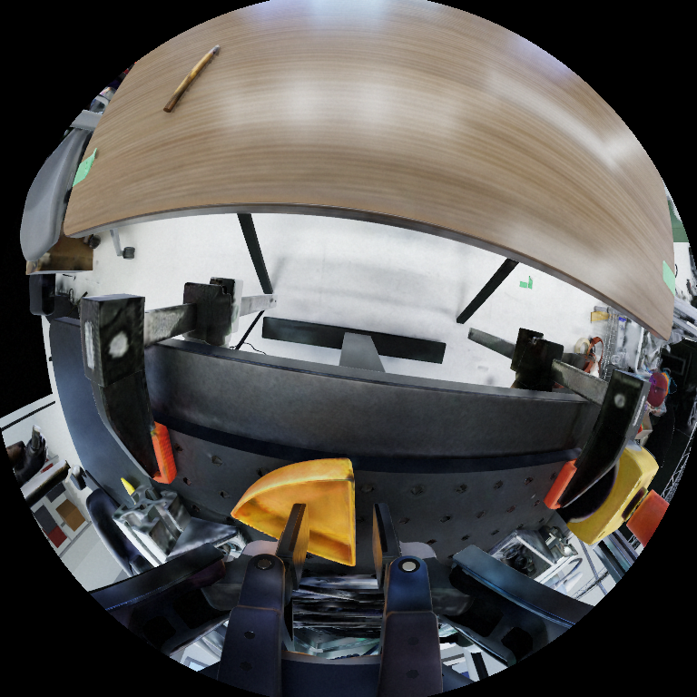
In the gripper's frame, the point at (525, 430) sits relative to its pointing line, up or down, at 0.034 metres up.
The left-right offset of the point at (186, 429) with respect to the end effector is 0.081 metres left.
The point at (525, 430) lies to the gripper's right.
